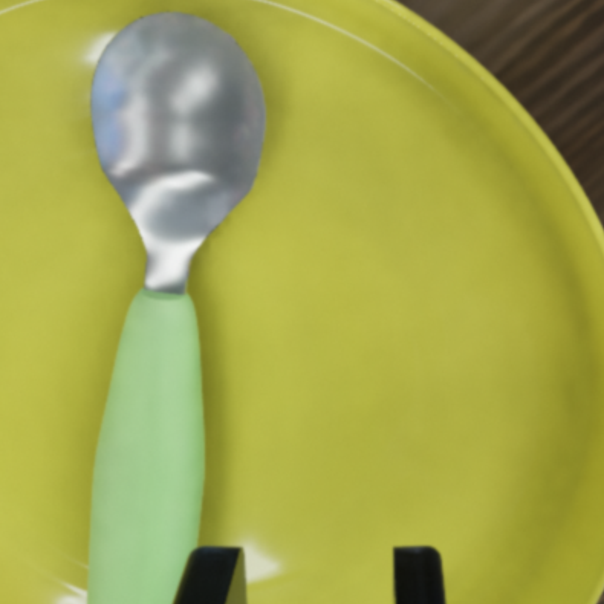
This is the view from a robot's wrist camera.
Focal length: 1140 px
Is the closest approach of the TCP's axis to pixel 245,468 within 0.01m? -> no
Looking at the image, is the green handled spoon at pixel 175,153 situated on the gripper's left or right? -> left
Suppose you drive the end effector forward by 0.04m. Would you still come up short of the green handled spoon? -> yes
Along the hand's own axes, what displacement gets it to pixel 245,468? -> left by 0.020m, down by 0.019m and forward by 0.070m
